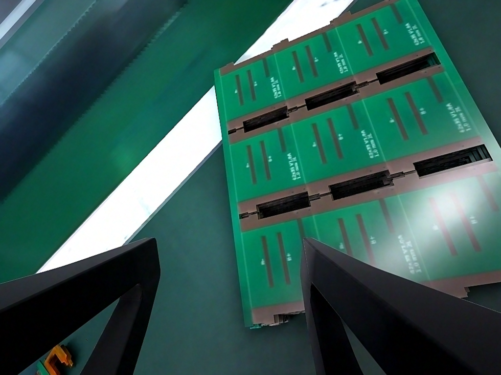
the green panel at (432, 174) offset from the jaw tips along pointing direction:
0.04 meters
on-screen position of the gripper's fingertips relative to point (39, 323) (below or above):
above
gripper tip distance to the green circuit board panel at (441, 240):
0.08 meters
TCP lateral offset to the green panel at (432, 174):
0.08 meters right
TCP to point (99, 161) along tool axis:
0.16 meters
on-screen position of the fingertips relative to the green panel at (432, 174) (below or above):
below
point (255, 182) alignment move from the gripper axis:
0.01 meters right, then 0.00 meters up
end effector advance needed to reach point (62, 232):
0.13 meters
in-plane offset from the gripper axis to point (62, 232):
0.15 meters left, then 0.07 meters down
